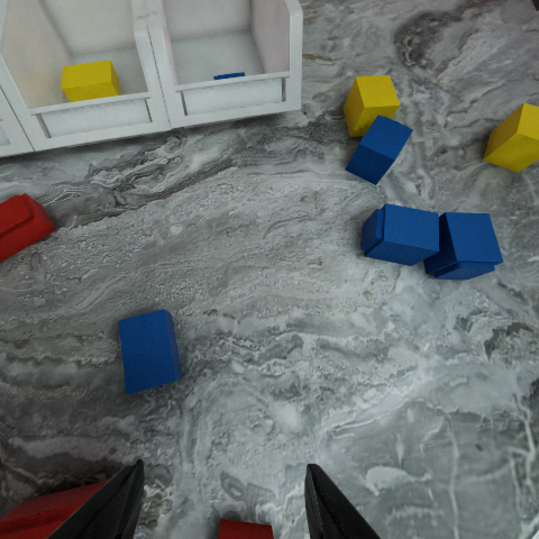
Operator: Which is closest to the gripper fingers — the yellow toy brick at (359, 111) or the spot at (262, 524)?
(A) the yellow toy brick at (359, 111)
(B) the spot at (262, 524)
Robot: B
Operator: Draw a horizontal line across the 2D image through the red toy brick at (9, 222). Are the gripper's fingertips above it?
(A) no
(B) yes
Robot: A
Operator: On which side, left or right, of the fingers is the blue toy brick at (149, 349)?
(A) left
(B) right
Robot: A
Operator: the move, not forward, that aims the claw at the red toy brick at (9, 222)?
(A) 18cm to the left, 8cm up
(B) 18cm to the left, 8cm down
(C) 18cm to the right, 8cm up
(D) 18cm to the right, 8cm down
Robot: A
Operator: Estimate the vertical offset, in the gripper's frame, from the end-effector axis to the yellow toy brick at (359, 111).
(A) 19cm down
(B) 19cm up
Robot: B
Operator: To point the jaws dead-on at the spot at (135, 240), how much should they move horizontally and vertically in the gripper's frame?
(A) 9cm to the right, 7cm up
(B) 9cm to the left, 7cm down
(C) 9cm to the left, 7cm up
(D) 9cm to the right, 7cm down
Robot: C
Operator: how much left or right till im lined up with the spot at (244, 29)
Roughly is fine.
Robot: 1cm to the right
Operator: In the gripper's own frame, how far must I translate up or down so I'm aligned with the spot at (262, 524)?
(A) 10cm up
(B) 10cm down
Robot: B
